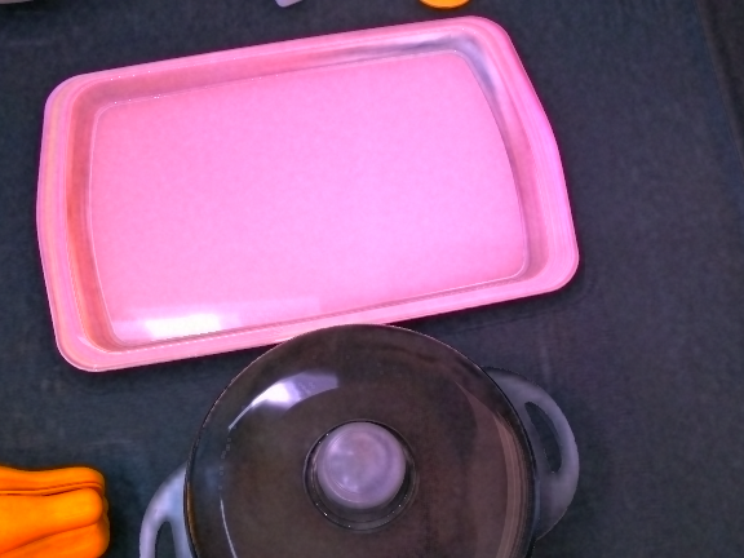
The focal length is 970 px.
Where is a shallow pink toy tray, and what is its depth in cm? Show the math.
Location: (217, 237)
Edges: (37, 232), (556, 145)
Apparent size = sqrt((556 - 37)**2 + (232 - 145)**2) = 526 px
True size ~ 22.8 cm
Distance from the camera = focal length * true size / apparent size = 970 * 22.8 / 526 = 42.0 cm
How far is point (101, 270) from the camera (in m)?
0.413
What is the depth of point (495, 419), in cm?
31.6
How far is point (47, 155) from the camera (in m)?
0.428
